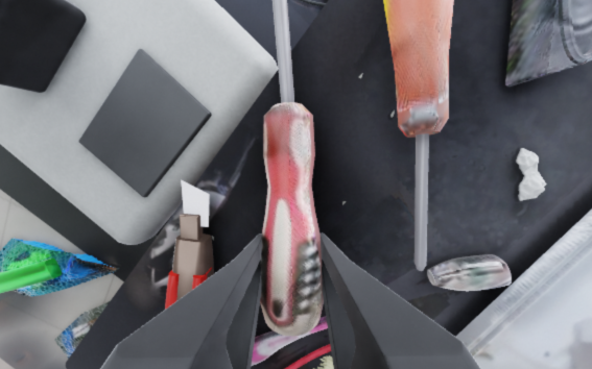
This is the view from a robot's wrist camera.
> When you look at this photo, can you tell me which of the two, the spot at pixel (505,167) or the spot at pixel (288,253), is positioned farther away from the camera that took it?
Comparing the spot at pixel (505,167) with the spot at pixel (288,253), the object at greater depth is the spot at pixel (505,167).
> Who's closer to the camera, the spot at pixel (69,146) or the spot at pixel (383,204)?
Looking at the spot at pixel (69,146) and the spot at pixel (383,204), what sits nearer the lens is the spot at pixel (383,204).
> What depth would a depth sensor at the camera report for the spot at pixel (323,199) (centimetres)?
From the lens, the spot at pixel (323,199) is about 13.0 cm away.
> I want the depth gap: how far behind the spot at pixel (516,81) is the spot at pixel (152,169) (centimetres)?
The spot at pixel (152,169) is more remote from the camera than the spot at pixel (516,81) by 23.0 cm.
